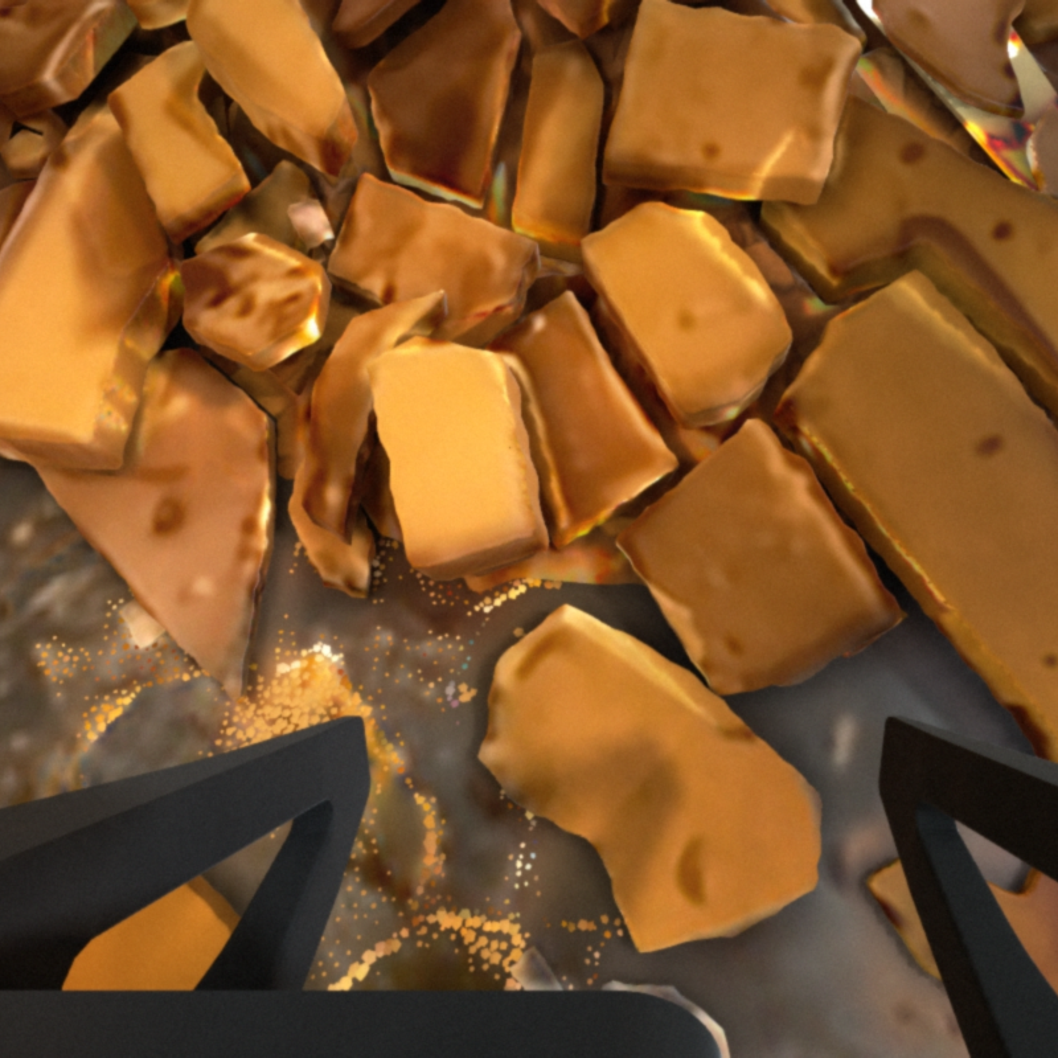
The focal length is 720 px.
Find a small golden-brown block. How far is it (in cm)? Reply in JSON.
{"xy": [741, 339], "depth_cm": 16.1}
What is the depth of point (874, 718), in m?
0.169
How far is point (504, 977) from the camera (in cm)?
15.3
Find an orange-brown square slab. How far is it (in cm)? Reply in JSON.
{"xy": [816, 591], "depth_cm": 14.8}
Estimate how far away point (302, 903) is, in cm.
9.7
